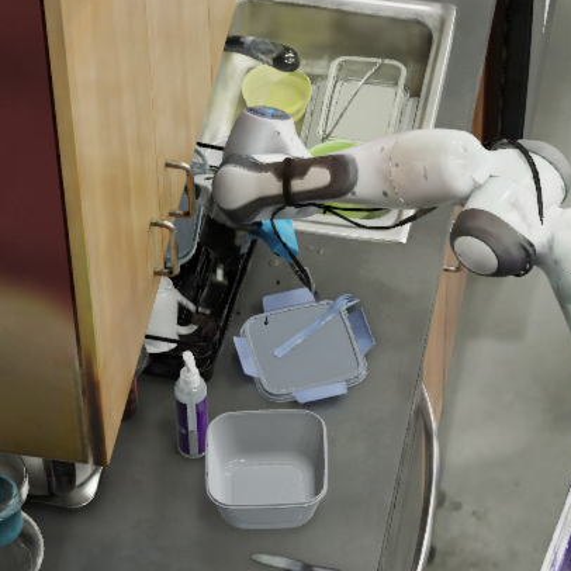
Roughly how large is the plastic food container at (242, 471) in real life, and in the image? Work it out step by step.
Actual size ≈ 17.7 cm
Edges: (205, 469), (327, 469)
Apparent size = 327 - 205 = 122 px
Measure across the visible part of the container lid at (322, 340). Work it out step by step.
Actual size ≈ 20.6 cm
Edges: (239, 359), (369, 330)
Apparent size = √((369 - 239)² + (359 - 330)²) = 133 px
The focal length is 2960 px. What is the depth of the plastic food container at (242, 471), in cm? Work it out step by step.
Distance = focal length · actual size / apparent size = 2960 · 17.7 / 122 = 429.4 cm
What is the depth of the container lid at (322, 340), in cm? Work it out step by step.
Distance = focal length · actual size / apparent size = 2960 · 20.6 / 133 = 458.5 cm
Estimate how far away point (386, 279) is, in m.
4.638
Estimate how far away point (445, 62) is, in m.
4.958
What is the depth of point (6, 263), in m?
3.473
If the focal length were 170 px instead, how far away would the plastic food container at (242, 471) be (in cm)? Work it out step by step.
Distance = focal length · actual size / apparent size = 170 · 17.7 / 122 = 24.7 cm
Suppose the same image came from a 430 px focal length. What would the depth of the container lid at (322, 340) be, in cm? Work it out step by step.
Distance = focal length · actual size / apparent size = 430 · 20.6 / 133 = 66.6 cm
